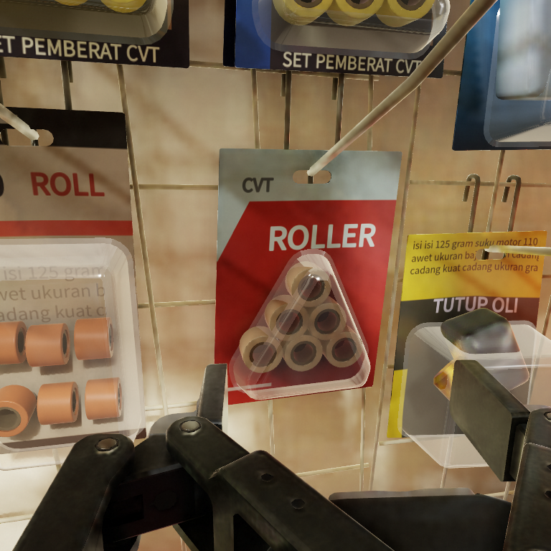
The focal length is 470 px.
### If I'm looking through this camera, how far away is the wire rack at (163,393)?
approx. 208 millimeters

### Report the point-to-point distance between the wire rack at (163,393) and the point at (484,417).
approx. 132 millimeters

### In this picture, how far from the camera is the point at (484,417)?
approx. 140 millimeters

